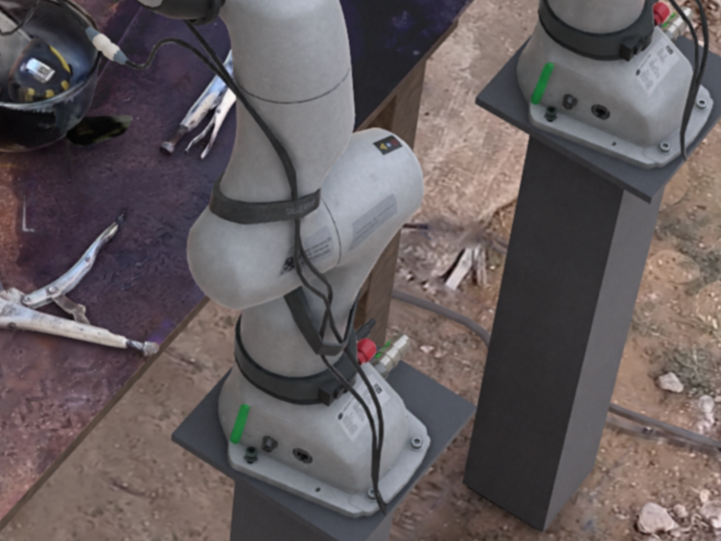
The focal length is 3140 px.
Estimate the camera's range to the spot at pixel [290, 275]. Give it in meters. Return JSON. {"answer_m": 3.00}
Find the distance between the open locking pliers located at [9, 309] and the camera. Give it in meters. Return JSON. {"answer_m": 3.37}
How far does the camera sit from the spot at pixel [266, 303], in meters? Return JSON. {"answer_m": 3.12}
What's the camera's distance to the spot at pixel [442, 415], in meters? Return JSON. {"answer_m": 3.33}
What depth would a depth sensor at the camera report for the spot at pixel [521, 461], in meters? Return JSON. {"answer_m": 4.15}
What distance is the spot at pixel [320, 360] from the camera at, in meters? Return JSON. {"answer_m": 3.17}
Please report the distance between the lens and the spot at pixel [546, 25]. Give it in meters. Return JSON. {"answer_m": 3.51}
